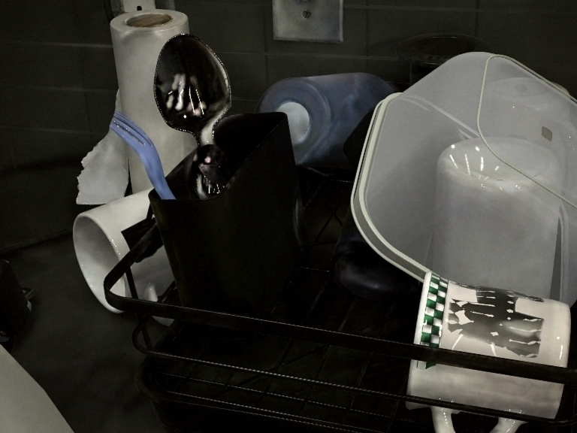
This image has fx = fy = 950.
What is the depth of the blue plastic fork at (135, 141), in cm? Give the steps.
Real size ≈ 6.1 cm
Edges: (115, 113), (169, 188)
Apparent size = √((169 - 115)² + (188 - 113)²) = 92 px
Distance = focal length × real size / apparent size = 950 × 6.1 / 92 = 63.0 cm
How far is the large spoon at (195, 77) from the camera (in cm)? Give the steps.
Real size ≈ 6.6 cm
Edges: (176, 129), (208, 45)
Apparent size = √((208 - 176)² + (129 - 45)²) = 90 px
Distance = focal length × real size / apparent size = 950 × 6.6 / 90 = 69.7 cm
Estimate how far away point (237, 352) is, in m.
0.703
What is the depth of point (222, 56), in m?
0.921
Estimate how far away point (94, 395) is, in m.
0.690
